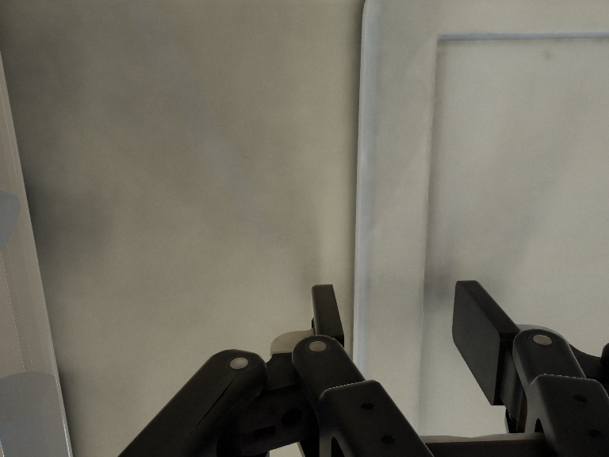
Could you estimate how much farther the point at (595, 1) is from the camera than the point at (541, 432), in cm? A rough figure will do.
My estimate is 5 cm.
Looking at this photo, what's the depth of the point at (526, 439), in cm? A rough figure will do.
9 cm.
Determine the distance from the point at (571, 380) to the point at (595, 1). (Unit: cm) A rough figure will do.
Best guess: 11 cm.
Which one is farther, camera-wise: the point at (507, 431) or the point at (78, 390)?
The point at (78, 390) is further.
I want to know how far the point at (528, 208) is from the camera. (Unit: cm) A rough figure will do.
Roughly 17 cm from the viewpoint.
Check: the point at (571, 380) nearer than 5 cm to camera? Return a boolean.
false
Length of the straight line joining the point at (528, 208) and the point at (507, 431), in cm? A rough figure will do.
Looks like 8 cm.
